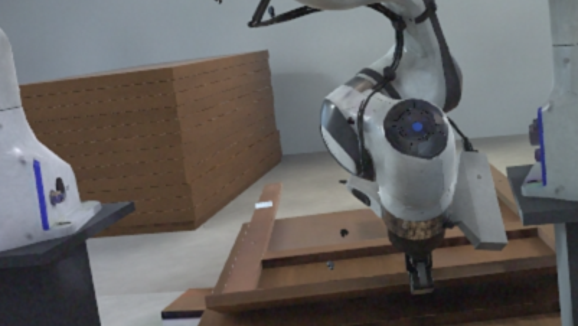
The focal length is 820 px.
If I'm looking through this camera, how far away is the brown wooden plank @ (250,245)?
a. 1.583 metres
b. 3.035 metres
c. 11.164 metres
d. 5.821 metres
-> a.
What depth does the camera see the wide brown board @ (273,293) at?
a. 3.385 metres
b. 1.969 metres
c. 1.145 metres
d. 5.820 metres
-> c.
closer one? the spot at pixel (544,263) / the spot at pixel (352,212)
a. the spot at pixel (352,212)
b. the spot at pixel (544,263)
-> b.
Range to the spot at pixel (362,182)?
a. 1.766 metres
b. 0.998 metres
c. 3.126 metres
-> b.
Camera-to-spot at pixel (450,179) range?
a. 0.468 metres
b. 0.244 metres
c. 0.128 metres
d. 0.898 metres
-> d.
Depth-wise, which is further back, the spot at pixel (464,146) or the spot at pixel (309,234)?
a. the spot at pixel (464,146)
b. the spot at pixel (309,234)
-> b.
